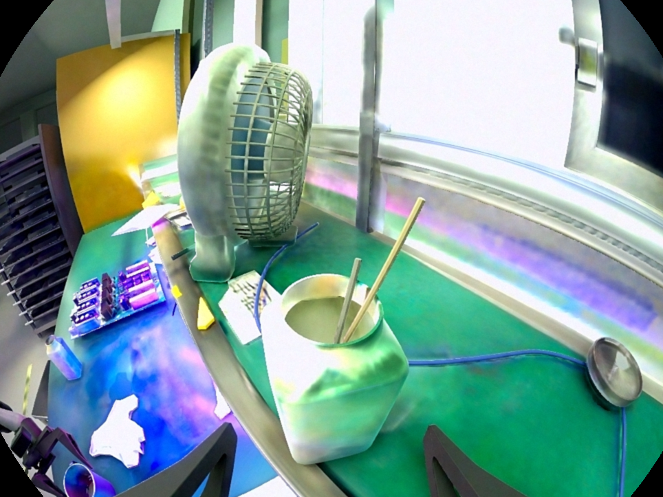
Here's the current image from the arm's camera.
What's nearer the camera in this picture, the desk fan at pixel (x=219, y=169) or the white cloth at pixel (x=125, y=435)?

The desk fan

Could you estimate how far the round lid at pixel (x=611, y=366) is from the camera?

Approx. 0.119 m

Let me know the depth of the grey stick at pixel (x=344, y=313).

Approx. 0.103 m

What's the depth of the circuit board at pixel (x=91, y=316) in this frame?

Approx. 0.522 m

What's the depth to point (x=357, y=387)?

Approx. 0.079 m

